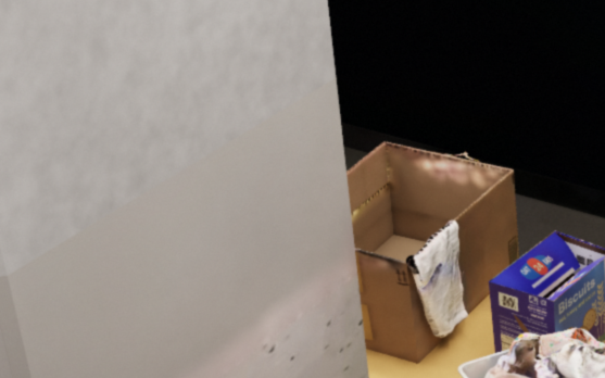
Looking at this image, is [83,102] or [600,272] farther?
[600,272]

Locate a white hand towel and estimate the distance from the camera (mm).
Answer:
[445, 307], 3553 mm

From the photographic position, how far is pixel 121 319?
7.951 feet

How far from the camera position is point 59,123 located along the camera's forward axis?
223.1cm

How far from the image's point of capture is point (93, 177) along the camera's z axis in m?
2.307

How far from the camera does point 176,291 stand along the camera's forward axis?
250.4 centimetres

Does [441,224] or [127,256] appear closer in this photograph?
[127,256]

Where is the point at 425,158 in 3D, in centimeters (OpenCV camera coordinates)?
(29.8, -7.5, 389.8)

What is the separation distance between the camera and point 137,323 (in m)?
2.453

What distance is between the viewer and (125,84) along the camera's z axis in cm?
231.0

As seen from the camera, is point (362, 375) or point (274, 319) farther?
point (362, 375)

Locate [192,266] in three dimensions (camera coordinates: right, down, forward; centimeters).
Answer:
(-17.2, 12.2, 251.9)

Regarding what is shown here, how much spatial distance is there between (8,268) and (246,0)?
566 millimetres

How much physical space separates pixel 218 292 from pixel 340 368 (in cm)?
40.4

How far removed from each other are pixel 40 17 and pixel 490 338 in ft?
5.766

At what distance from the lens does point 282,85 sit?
2.579 metres

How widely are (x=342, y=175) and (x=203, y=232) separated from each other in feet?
1.120

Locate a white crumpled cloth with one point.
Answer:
[580,364]

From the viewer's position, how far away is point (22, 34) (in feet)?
7.027
